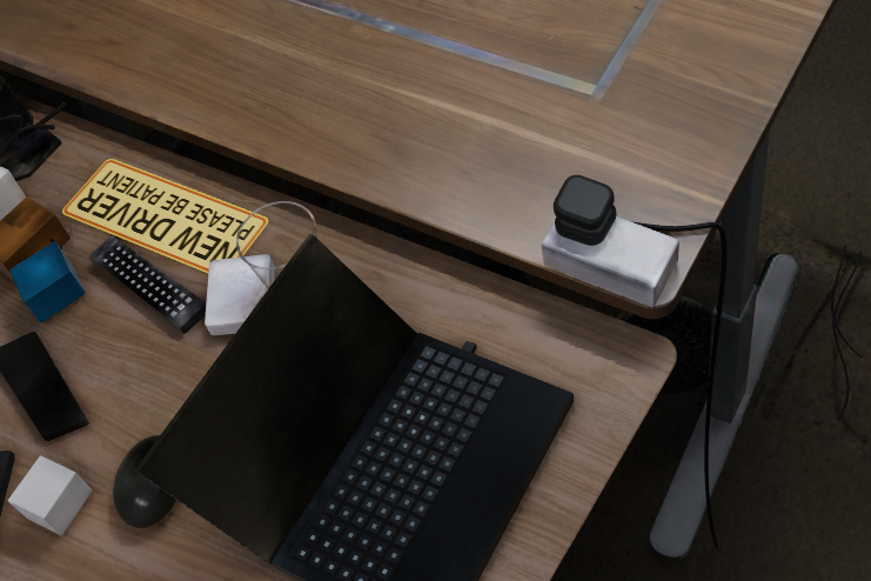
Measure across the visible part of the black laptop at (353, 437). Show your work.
Physical size ≈ 34.4 cm
Endpoints: (218, 355), (505, 530)
Size in the image = √((505 − 218)² + (530 − 355)²) = 336 px
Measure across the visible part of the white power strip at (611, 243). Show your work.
Physical size ≈ 8.0 cm
Endpoints: (596, 284), (622, 218)
Size in the image = √((622 − 596)² + (284 − 218)²) = 71 px
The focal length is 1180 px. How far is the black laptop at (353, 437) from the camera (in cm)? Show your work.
Depth = focal length × physical size / size in the image = 1180 × 34.4 / 336 = 120.8 cm
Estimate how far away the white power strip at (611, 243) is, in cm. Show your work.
Depth = focal length × physical size / size in the image = 1180 × 8.0 / 71 = 133.0 cm
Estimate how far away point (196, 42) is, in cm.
163.9
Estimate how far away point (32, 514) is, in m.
1.238
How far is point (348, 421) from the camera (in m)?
1.295
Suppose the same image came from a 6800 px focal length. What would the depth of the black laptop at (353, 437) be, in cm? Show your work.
Depth = focal length × physical size / size in the image = 6800 × 34.4 / 336 = 696.2 cm
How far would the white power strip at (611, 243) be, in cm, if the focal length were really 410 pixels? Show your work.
Depth = focal length × physical size / size in the image = 410 × 8.0 / 71 = 46.2 cm
